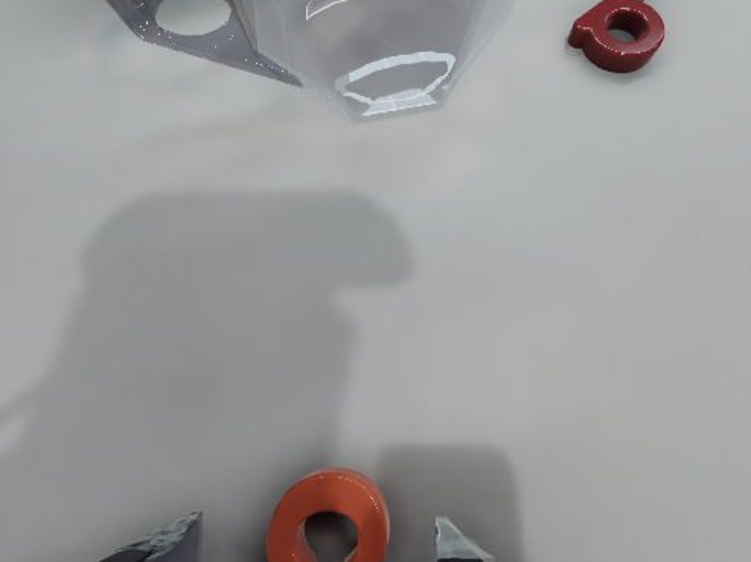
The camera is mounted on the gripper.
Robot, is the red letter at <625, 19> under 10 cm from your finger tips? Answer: No.
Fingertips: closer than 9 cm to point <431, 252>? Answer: Yes.
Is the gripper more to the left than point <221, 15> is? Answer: No.
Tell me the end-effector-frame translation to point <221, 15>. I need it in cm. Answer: left: 4.5, up: 13.3, forward: 4.9
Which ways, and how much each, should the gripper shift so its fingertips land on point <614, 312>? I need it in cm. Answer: right: 6.6, up: 4.0, forward: 2.1
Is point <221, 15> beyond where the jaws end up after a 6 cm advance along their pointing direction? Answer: No.
